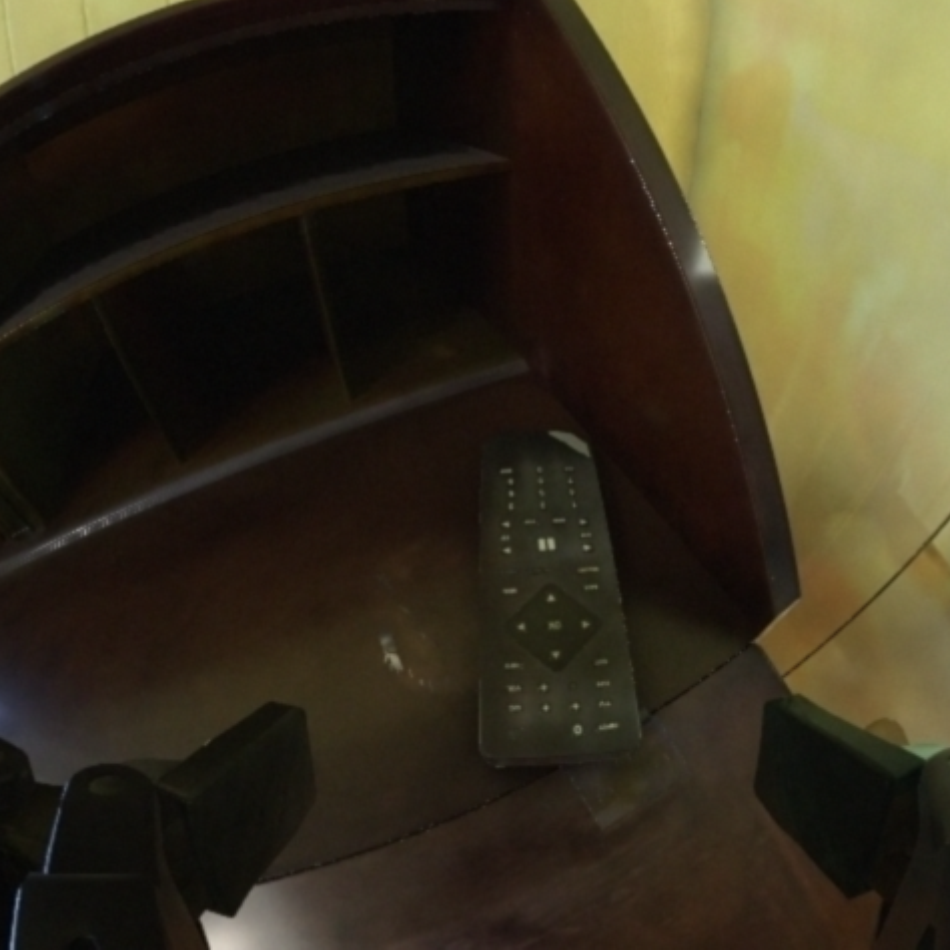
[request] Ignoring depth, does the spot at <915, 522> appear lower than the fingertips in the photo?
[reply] No
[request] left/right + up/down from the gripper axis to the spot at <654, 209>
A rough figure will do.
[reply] 5 centimetres to the right and 16 centimetres up
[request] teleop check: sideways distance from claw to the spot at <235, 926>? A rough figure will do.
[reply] 11 centimetres to the left
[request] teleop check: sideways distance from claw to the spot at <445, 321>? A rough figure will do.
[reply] 6 centimetres to the left
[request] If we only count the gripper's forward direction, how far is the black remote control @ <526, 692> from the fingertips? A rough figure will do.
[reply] Roughly 7 centimetres
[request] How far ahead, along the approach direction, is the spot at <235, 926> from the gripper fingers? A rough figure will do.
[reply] Roughly 3 centimetres
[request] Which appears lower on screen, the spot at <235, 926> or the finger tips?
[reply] The spot at <235, 926>
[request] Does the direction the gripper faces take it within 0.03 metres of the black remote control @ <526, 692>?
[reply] Yes
